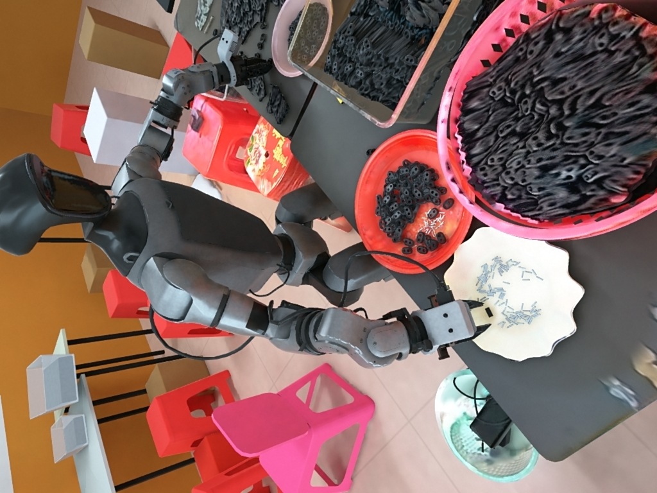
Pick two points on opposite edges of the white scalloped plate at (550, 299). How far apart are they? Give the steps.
Actual size ≈ 18.6 cm
Opposite edges: (444, 280), (572, 311)
Size in the image = sqrt((572 - 444)^2 + (311 - 280)^2) = 132 px
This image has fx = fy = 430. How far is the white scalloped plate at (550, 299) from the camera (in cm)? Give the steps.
Distance = focal length * actual size / size in the image = 430 * 18.6 / 132 = 60.6 cm
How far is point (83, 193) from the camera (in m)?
0.628
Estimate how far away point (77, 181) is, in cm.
64.3
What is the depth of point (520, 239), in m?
0.611
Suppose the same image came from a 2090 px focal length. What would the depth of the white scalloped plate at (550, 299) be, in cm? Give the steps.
Distance = focal length * actual size / size in the image = 2090 * 18.6 / 132 = 294.5 cm
